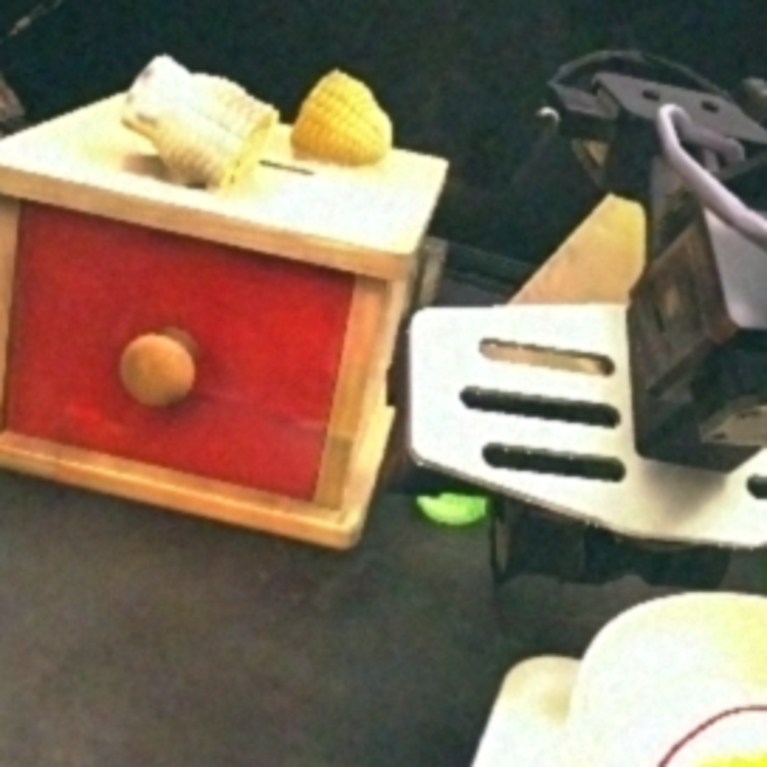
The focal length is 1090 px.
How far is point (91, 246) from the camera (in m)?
0.36
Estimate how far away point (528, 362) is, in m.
0.49
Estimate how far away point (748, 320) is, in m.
0.21
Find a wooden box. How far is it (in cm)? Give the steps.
Location: (272, 351)
Endpoints: (135, 501), (203, 183)
Apparent span = sqrt((203 - 135)^2 + (501 - 183)^2) = 325 px
Physical span: about 11.4 cm
Distance = focal length * physical span / apparent span = 1090 * 11.4 / 325 = 38.2 cm
